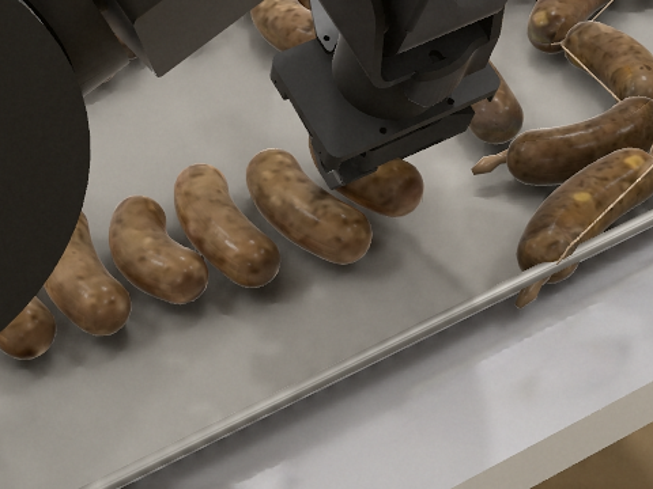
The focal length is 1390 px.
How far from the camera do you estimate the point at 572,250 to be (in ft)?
2.347

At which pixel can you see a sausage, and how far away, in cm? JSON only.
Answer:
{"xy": [168, 266], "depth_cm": 73.6}

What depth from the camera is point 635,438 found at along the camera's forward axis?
1.607 metres

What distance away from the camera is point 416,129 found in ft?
2.278

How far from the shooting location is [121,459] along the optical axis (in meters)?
0.673

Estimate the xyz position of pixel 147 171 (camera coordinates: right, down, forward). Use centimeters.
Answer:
(-10.9, -4.4, 85.1)

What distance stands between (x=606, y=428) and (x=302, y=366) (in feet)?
0.505

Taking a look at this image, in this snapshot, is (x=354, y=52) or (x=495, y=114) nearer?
(x=354, y=52)

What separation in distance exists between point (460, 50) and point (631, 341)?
0.173 m

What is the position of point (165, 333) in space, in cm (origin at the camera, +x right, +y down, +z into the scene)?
(-8.5, 4.7, 73.8)

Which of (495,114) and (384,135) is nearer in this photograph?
(384,135)

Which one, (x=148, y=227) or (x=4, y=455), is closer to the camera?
(x=4, y=455)

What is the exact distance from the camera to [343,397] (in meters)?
0.690

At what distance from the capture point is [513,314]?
72.1 centimetres

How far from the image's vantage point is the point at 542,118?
2.774 feet

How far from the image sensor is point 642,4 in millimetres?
931

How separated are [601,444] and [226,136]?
31.9cm

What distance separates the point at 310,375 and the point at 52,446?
0.133m
